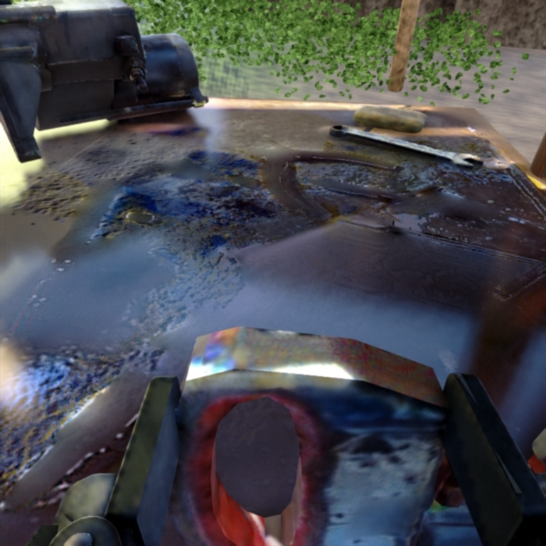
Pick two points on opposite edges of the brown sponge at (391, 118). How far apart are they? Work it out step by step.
Actual size ≈ 10.6 cm
Edges: (354, 113), (425, 124)
Size in the image = √((425 - 354)² + (124 - 113)²) = 72 px
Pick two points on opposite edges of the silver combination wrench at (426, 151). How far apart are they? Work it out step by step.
Actual size ≈ 21.0 cm
Edges: (329, 129), (482, 164)
Size in the image = √((482 - 329)² + (164 - 129)²) = 157 px
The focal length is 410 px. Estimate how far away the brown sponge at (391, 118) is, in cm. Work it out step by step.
Depth = focal length × actual size / size in the image = 410 × 10.6 / 72 = 60.4 cm
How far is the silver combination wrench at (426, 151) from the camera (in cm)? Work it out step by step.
Depth = focal length × actual size / size in the image = 410 × 21.0 / 157 = 54.8 cm
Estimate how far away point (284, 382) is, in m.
0.100
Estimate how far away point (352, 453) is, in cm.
11.6
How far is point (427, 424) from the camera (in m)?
0.109
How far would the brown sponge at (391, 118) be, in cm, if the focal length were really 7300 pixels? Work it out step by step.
Depth = focal length × actual size / size in the image = 7300 × 10.6 / 72 = 1074.7 cm
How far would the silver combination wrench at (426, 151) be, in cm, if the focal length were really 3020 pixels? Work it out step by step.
Depth = focal length × actual size / size in the image = 3020 × 21.0 / 157 = 403.9 cm
